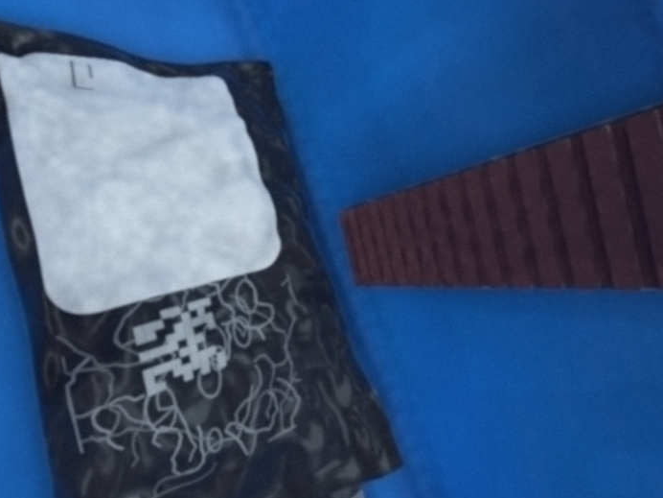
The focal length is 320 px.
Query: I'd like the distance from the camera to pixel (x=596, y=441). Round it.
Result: From the viewpoint of this photo, pixel (x=596, y=441) is 3 in away.
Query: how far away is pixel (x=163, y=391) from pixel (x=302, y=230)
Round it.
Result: A straight line from pixel (x=302, y=230) to pixel (x=163, y=391) would be 2 in long.
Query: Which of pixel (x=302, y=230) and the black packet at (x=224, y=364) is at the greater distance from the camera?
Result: When pixel (x=302, y=230) and the black packet at (x=224, y=364) are compared by camera distance, the farther is pixel (x=302, y=230).
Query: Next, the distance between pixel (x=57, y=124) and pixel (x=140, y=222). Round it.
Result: The 3D distance between pixel (x=57, y=124) and pixel (x=140, y=222) comes to 1 in.
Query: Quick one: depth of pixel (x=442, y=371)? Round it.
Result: Pixel (x=442, y=371) has a depth from the camera of 4 in.
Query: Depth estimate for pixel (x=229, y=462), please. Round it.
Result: From the lens, pixel (x=229, y=462) is about 3 in away.
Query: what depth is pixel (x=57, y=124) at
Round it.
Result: From where the picture was taken, pixel (x=57, y=124) is about 2 in away.
